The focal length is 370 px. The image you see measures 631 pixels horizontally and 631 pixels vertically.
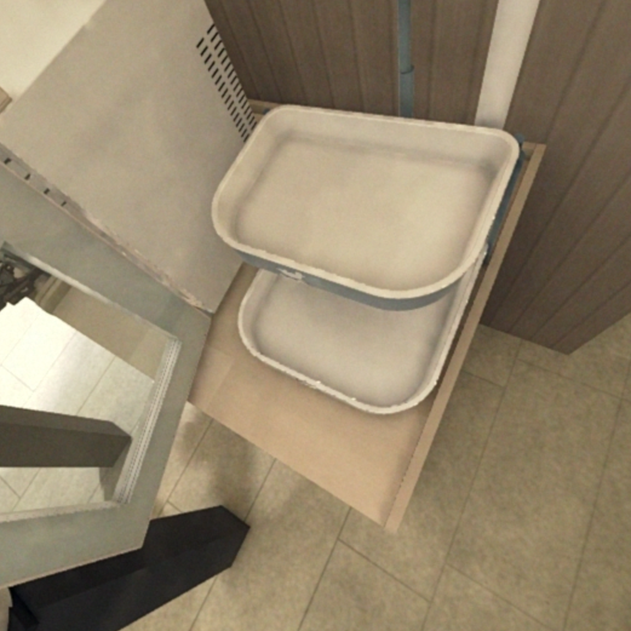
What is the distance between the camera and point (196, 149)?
524mm

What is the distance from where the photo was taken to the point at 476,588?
1.204m

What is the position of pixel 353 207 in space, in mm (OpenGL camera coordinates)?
(48, 144, -484)

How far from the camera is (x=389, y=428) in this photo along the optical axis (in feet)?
1.901

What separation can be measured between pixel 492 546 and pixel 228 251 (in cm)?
122.9

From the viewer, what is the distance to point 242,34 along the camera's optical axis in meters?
0.722

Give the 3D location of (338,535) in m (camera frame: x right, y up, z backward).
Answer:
(0.072, -0.752, -1.325)

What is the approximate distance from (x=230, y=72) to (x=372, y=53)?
0.908 ft

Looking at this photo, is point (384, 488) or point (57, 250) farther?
point (384, 488)

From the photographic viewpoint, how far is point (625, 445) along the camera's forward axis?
1.252 metres

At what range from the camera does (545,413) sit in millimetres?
1327

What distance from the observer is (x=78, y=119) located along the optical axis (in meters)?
0.362

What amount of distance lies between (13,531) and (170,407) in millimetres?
249

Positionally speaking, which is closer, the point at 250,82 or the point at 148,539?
the point at 250,82

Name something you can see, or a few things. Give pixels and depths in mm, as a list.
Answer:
- white dish (285, 202): 512 mm

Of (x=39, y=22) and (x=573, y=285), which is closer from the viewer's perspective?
(x=39, y=22)

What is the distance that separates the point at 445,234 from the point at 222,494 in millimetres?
1380

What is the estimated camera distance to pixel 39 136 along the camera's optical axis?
336 mm
